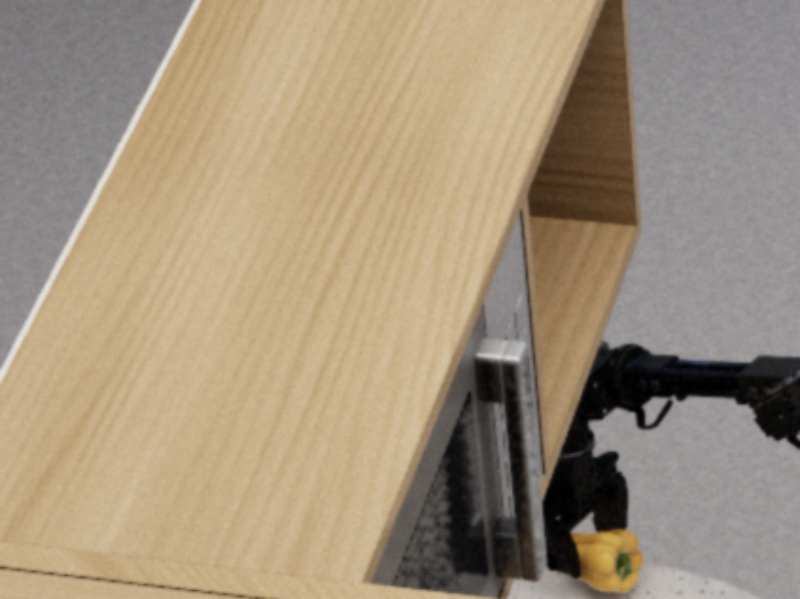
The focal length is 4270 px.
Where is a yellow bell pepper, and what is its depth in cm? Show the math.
Location: (617, 562)
Edges: (605, 533), (611, 591)
Apparent span = √((611 - 605)² + (591 - 533)²) = 58 px
Physical span ≈ 4.5 cm
Depth = focal length × physical span / apparent span = 4270 × 4.5 / 58 = 331.3 cm
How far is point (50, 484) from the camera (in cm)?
241.5
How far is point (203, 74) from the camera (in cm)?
271.2
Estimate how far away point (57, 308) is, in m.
2.54
